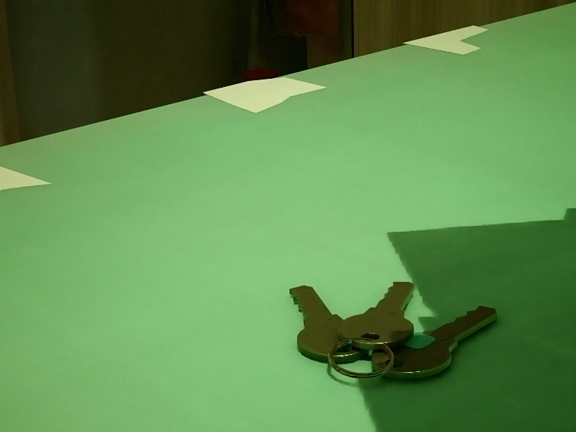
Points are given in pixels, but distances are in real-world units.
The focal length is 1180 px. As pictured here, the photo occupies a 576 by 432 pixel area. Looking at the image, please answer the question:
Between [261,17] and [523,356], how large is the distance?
1.363 m

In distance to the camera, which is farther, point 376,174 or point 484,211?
point 376,174

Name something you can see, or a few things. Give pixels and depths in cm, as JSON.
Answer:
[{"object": "keys", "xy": [422, 349], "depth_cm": 28.9}]

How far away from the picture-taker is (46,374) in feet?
0.954

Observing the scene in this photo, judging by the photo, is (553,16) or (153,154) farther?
(553,16)

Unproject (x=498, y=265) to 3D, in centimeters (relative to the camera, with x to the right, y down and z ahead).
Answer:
(6.1, 1.4, 34.2)

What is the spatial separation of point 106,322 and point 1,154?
169 millimetres

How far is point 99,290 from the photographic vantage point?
0.337 metres

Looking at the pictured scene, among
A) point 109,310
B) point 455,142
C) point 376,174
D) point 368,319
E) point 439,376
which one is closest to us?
point 439,376

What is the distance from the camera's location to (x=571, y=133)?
459 mm

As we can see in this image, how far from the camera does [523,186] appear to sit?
0.405m

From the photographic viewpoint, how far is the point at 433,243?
36.0 centimetres

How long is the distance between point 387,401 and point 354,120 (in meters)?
0.234

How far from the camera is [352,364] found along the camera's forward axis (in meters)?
0.289

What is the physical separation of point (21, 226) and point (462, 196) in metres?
0.147

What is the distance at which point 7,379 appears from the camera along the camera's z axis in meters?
0.289

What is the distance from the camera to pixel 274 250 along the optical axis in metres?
0.360

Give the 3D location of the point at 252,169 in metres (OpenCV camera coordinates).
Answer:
(-0.013, -0.017, 0.435)
